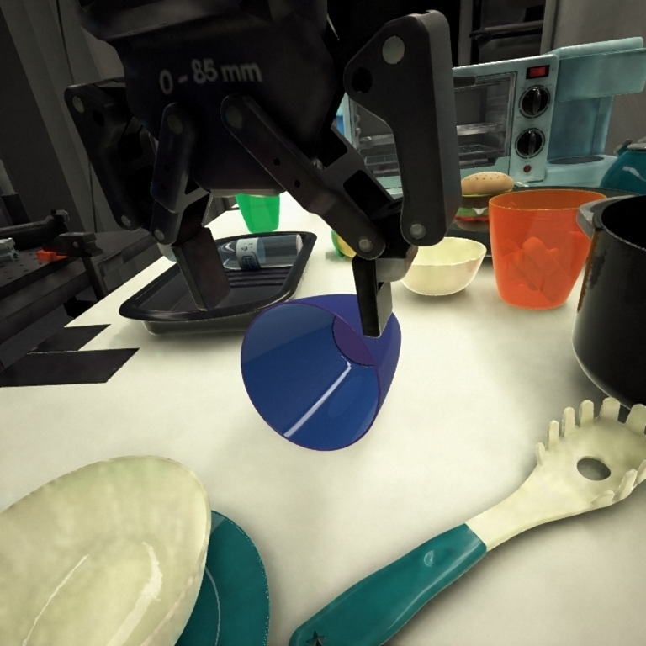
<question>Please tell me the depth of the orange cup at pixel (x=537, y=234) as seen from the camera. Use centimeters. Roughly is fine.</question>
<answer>The depth is 28 cm.</answer>
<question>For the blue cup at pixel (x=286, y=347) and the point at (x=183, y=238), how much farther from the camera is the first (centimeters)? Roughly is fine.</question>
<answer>5 cm more distance.</answer>
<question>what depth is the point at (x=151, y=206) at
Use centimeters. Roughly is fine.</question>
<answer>18 cm.</answer>
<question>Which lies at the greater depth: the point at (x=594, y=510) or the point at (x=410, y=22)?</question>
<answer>I think the point at (x=594, y=510).</answer>
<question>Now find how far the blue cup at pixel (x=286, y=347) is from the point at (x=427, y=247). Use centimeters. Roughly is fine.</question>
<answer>22 cm or so.</answer>
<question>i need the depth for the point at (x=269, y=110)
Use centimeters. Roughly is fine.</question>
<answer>Approximately 12 cm.</answer>
